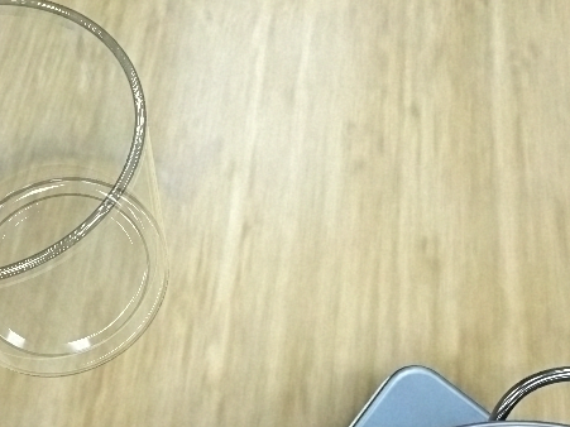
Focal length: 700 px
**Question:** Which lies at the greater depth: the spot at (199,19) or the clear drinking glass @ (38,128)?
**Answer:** the spot at (199,19)

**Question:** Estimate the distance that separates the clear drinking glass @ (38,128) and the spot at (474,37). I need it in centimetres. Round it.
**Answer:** Around 20 cm.

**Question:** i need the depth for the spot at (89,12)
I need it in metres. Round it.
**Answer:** Estimated at 0.32 m.

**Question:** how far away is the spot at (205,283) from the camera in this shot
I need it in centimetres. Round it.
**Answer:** 26 cm, roughly.

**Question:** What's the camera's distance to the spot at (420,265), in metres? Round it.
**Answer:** I'd say 0.27 m.

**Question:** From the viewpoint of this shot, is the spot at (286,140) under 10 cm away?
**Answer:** No.

